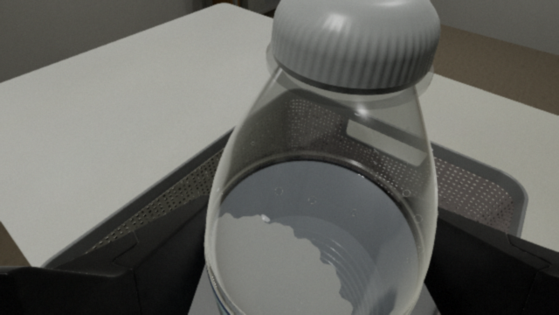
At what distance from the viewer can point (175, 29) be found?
822mm

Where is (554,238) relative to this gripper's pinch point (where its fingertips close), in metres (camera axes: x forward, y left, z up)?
(0.284, -0.352, -0.087)

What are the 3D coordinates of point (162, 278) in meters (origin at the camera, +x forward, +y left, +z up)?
(0.067, 0.026, -0.027)

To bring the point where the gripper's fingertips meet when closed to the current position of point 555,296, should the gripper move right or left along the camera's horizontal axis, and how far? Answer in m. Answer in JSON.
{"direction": "right", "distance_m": 0.042}

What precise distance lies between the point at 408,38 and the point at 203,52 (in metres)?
0.76

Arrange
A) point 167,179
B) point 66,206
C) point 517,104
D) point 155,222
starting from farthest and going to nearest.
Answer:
point 517,104, point 66,206, point 167,179, point 155,222

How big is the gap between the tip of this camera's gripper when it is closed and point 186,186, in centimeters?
23.4

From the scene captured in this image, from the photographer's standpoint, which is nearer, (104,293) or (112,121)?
(104,293)

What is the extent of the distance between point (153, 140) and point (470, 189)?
0.47 m

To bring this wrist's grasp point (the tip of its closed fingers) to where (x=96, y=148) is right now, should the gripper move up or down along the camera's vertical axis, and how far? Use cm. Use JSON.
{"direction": "up", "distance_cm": 3.4}

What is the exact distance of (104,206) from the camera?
1.364 feet

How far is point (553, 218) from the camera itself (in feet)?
1.36

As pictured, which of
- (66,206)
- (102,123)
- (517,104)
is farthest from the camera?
(517,104)

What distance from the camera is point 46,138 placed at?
51.0cm

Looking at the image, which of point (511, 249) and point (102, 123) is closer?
point (511, 249)

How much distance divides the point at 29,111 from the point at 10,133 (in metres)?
0.06

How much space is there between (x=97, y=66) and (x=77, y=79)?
5.9 cm

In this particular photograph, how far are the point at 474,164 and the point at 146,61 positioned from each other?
0.68m

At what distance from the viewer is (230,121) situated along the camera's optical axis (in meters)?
0.55

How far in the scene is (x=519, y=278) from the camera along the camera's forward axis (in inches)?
2.39

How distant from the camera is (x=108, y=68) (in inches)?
26.46

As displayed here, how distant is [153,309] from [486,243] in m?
0.08

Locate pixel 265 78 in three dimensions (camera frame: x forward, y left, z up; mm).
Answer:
(654, 30, 172)

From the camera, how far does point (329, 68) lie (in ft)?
0.13

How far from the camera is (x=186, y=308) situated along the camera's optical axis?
82mm

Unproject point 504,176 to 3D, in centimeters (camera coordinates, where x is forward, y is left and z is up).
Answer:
(30.3, -22.7, -1.9)

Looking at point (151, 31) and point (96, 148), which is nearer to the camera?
point (96, 148)
